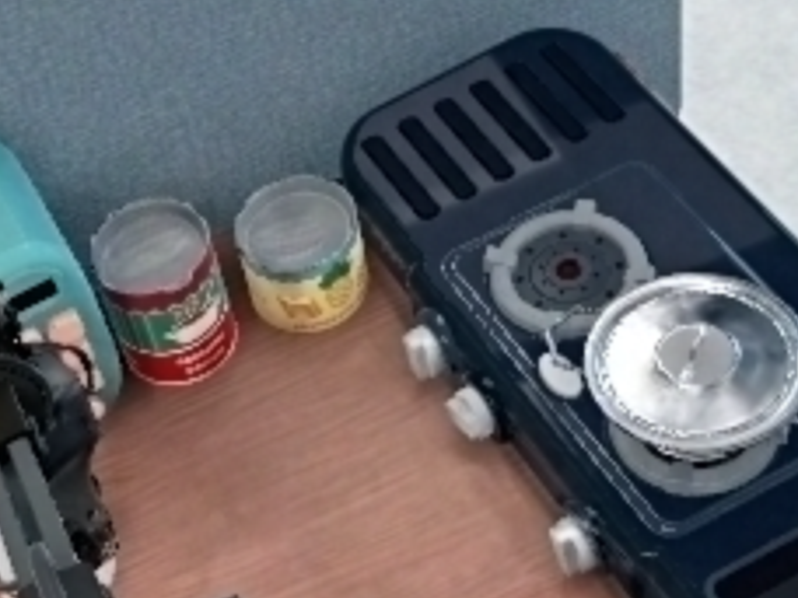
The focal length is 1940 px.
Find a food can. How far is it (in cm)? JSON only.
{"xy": [169, 260], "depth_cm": 102.4}
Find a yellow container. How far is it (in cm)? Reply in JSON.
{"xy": [306, 232], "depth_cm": 104.9}
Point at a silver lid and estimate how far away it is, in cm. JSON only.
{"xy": [694, 354], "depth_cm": 88.1}
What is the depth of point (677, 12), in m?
1.17
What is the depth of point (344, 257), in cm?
103.2
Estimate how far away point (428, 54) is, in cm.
111.5
